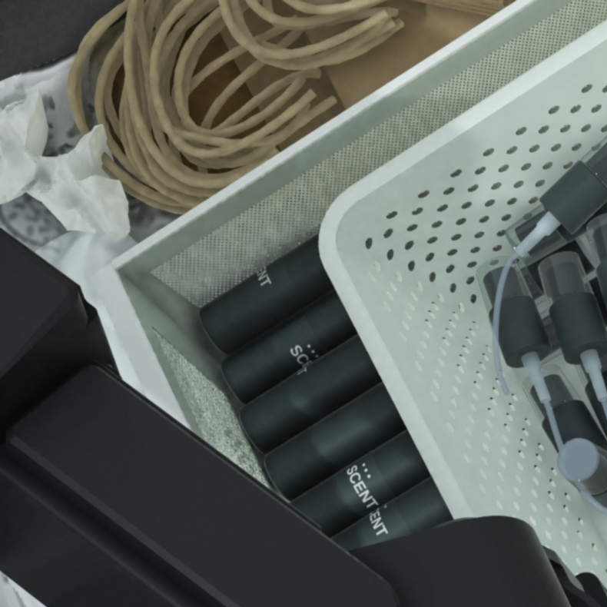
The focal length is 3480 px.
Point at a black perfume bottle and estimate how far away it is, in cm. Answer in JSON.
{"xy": [283, 282], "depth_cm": 143.8}
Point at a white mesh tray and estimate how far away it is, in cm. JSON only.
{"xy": [144, 301], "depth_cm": 141.5}
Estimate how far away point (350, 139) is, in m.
1.399
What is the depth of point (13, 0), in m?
1.553
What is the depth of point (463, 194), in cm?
141.0
